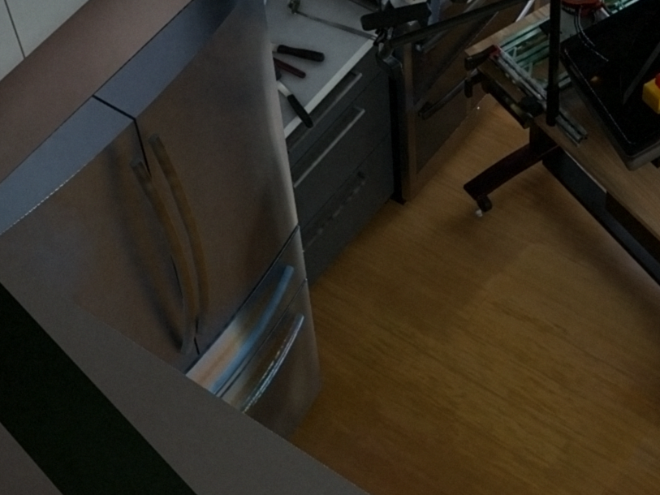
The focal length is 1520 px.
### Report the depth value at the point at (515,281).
4.78m

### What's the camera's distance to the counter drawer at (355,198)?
4.69m

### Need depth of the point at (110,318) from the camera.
3.27m

